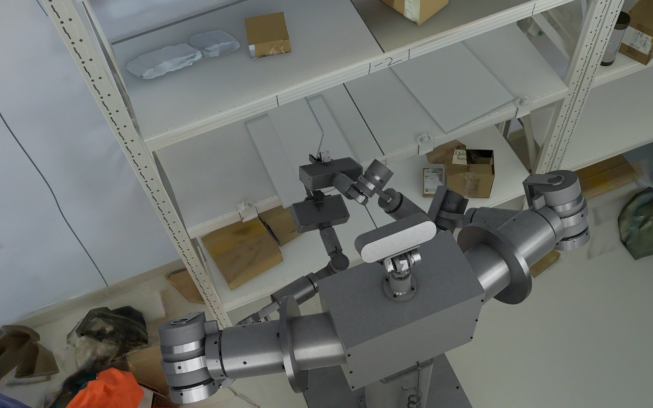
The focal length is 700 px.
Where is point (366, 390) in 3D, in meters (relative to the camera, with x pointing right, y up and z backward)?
(0.125, -0.588, -2.196)

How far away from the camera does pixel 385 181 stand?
187.3 centimetres

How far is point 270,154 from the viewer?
236.7 centimetres

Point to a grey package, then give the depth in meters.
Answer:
(150, 67), 1.920 meters

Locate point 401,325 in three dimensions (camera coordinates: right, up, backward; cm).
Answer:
(15.6, -25.4, -145.6)

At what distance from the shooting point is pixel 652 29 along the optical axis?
234.4 centimetres

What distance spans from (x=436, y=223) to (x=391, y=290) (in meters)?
0.569

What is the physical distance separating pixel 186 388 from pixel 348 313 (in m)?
0.413

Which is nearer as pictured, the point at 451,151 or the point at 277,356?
the point at 277,356

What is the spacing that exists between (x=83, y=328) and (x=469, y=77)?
1859 millimetres

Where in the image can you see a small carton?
(261, 32)

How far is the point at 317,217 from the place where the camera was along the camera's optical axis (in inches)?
83.06

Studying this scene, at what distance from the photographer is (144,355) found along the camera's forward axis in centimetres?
294.2

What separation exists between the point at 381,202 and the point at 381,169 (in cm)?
12.1

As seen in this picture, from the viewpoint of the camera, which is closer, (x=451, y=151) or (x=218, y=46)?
(x=218, y=46)

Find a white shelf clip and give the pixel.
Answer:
[524, 102]

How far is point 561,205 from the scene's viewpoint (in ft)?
5.511

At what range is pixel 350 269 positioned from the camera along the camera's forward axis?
153.4cm

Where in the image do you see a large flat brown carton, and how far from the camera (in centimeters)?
(257, 253), 276.7 centimeters

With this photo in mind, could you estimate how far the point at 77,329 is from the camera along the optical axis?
291.8cm

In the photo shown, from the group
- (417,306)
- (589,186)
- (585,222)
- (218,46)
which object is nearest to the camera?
(417,306)
